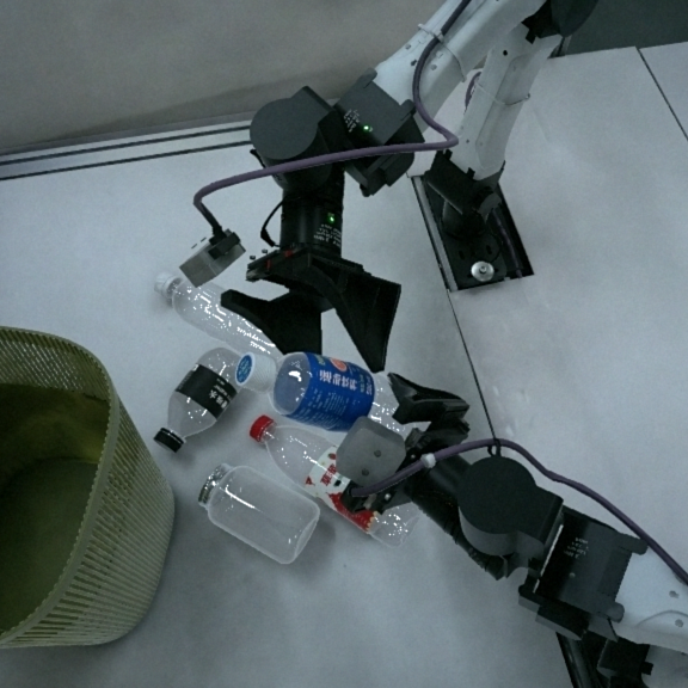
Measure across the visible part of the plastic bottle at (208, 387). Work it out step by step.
Physical size ≈ 12.2 cm
Edges: (171, 436), (235, 353)
Size in the image = √((235 − 171)² + (436 − 353)²) = 105 px
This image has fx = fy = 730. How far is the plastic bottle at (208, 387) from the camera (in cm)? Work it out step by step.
Distance = focal length × physical size ÷ size in the image = 730 × 12.2 ÷ 105 = 84.8 cm
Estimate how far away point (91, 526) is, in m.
0.560
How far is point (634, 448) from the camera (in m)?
0.935
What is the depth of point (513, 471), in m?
0.516
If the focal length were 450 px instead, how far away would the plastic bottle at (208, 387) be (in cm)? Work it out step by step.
Distance = focal length × physical size ÷ size in the image = 450 × 12.2 ÷ 105 = 52.3 cm
